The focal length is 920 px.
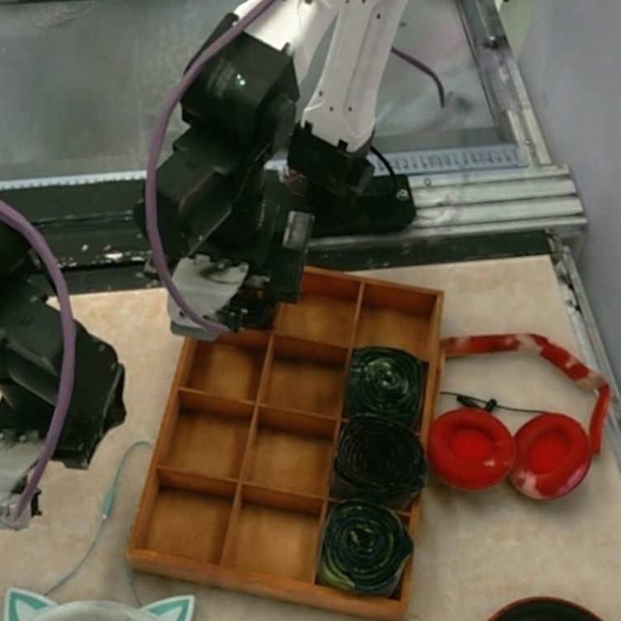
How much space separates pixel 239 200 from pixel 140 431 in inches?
12.32

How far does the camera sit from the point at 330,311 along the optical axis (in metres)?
1.039

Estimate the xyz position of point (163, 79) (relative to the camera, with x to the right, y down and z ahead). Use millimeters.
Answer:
(-201, -316, 1255)

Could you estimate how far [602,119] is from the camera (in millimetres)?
1079

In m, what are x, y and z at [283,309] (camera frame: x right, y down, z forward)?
(-0.031, -0.001, 1.036)

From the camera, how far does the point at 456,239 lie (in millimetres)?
1110

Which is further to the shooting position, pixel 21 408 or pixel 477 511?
pixel 477 511

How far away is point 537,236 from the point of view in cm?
112.0

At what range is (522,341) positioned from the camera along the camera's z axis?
1.007 m

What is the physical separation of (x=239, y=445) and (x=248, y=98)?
404mm

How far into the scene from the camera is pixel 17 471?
687mm

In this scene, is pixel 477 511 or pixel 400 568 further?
pixel 477 511

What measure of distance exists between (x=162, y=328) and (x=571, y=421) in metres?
0.445

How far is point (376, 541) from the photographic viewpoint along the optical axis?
0.851m

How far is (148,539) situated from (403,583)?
25.0 centimetres

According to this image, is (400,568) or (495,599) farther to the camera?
(495,599)

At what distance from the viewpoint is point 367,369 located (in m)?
0.936
